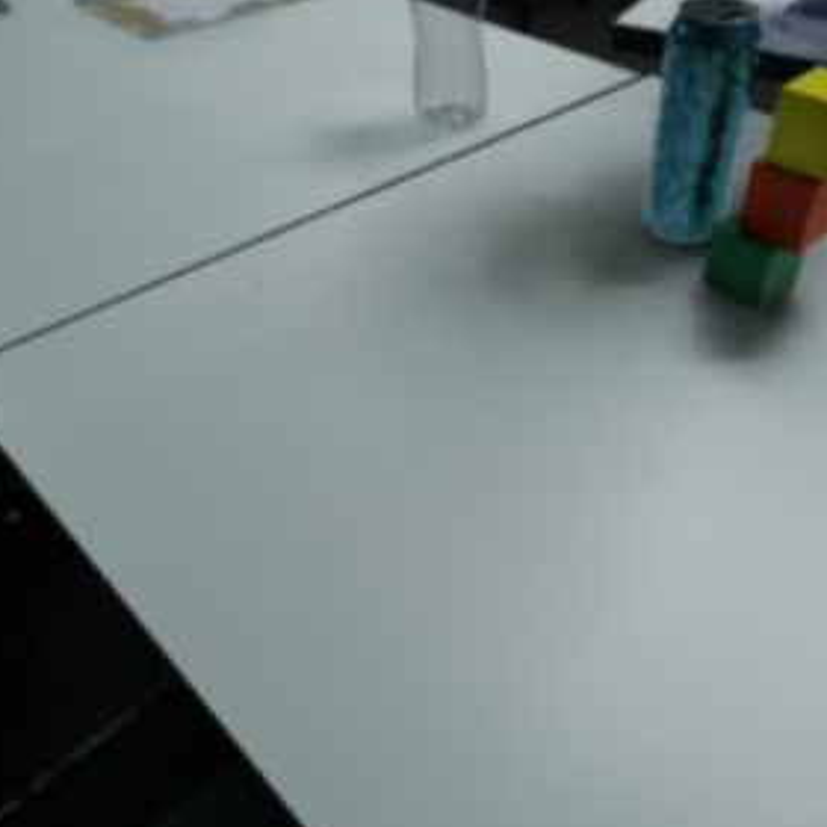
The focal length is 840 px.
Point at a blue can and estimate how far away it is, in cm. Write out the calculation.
Position in the image: (719, 104)
Edges: (655, 111), (744, 125)
Span in pixels = √((744 - 655)² + (125 - 111)²) = 90 px
Physical span ≈ 6.4 cm
Depth = focal length · physical span / span in pixels = 840 · 6.4 / 90 = 59.7 cm
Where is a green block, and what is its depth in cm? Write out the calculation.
Position in the image: (748, 273)
Edges: (709, 239), (791, 288)
Span in pixels = √((791 - 709)² + (288 - 239)²) = 96 px
Physical span ≈ 7.2 cm
Depth = focal length · physical span / span in pixels = 840 · 7.2 / 96 = 63.0 cm
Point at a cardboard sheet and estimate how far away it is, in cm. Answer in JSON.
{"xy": [190, 10], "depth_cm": 107.0}
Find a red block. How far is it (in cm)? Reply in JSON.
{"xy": [784, 196], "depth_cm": 55.4}
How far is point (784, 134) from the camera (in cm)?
53.7
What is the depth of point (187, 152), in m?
0.788
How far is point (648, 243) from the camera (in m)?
0.672
